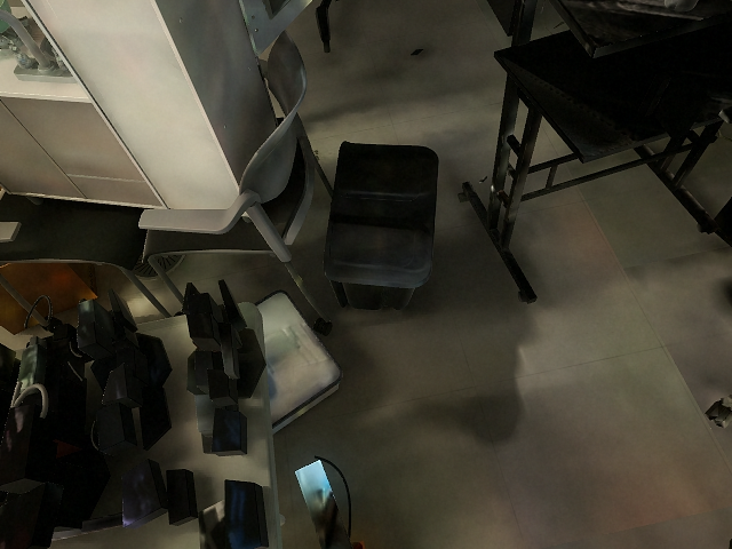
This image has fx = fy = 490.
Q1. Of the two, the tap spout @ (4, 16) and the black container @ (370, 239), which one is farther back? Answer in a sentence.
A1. I'd go with the black container.

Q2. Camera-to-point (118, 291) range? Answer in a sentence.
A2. Point (118, 291) sits about 1.83 m away.

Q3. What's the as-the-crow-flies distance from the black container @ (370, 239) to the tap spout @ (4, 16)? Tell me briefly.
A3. Estimated: 0.98 m.

